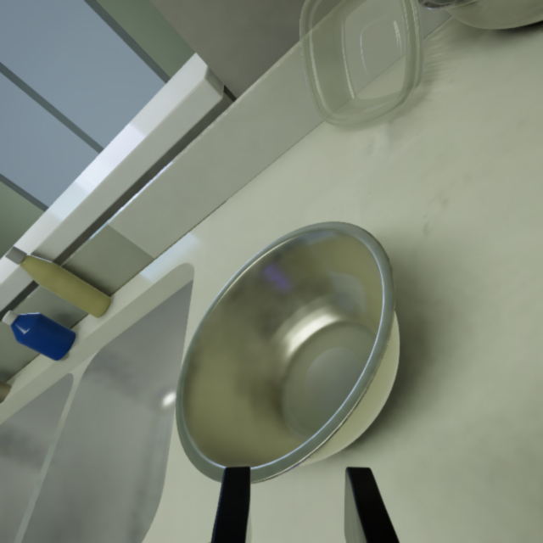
1. How far is point (533, 430) laterally from where the fingertips are?
Right 13.4 cm.
2. How far is point (168, 520) laterally from where the fingertips are?
Left 9.9 cm.
3. How far is point (467, 372) laterally from where the fingertips are?
Right 11.9 cm.
